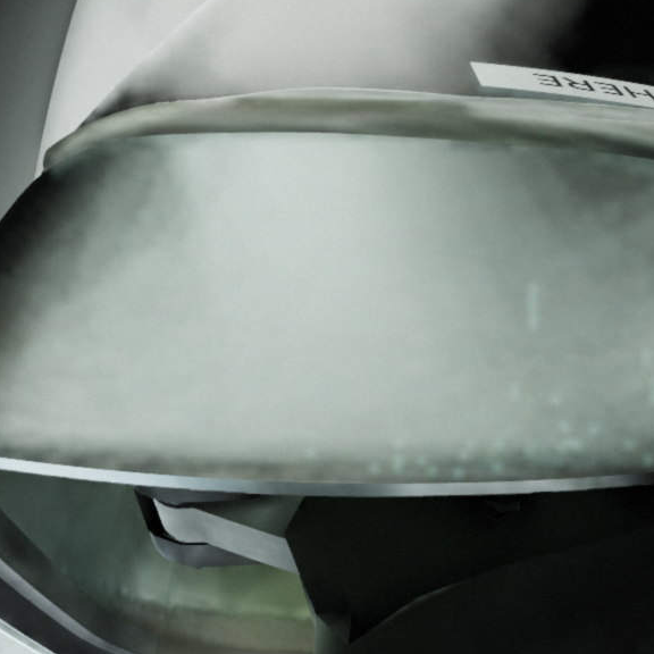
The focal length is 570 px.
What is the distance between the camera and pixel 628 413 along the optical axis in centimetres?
3.4

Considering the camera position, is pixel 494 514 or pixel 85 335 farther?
pixel 494 514

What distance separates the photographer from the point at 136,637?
111 mm

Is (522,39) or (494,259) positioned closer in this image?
(494,259)

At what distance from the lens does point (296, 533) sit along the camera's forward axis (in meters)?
0.075

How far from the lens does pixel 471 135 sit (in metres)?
0.062

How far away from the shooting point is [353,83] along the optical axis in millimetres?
75

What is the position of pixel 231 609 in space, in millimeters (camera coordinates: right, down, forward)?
(-24, 68, 127)

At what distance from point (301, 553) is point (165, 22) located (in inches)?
8.69

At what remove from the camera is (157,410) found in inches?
1.40

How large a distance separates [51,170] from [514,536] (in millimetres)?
76

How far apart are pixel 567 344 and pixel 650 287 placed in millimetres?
12

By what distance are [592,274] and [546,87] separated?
1.75 inches

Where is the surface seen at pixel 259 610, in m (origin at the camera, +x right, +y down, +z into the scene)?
(-0.018, 0.068, 0.127)

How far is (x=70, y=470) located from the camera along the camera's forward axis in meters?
0.033

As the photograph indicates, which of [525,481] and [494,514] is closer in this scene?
[525,481]

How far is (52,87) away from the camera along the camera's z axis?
0.229 meters

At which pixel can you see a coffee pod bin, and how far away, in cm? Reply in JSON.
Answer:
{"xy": [353, 198], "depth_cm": 5.3}
